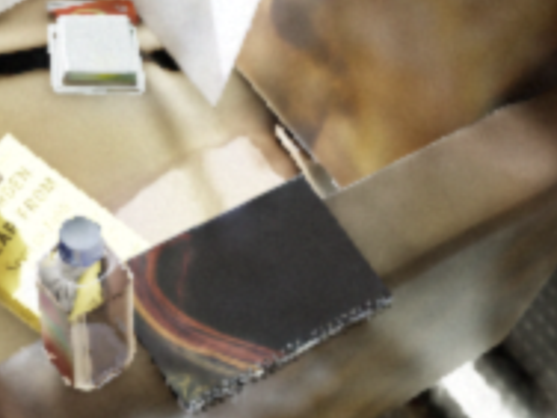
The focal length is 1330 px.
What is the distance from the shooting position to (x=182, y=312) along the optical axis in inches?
45.54

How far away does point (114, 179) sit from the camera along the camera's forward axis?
1497mm

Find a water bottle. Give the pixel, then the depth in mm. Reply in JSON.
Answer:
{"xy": [87, 306], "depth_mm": 1004}

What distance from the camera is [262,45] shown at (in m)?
1.572

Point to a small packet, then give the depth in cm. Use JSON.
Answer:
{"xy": [96, 63], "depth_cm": 157.1}

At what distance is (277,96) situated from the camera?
158.1 centimetres

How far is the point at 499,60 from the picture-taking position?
1334mm

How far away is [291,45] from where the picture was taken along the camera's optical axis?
1528mm

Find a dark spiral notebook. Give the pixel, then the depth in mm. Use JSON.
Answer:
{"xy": [197, 289], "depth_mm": 1171}

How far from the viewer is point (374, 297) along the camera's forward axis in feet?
3.917

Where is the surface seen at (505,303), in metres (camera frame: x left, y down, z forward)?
(-0.277, 0.116, 1.611)

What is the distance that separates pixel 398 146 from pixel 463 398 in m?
0.627

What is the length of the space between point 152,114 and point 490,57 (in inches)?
16.70

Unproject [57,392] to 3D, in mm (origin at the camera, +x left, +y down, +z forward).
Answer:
(180, 151, 1109)

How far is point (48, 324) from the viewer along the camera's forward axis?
105.5 centimetres
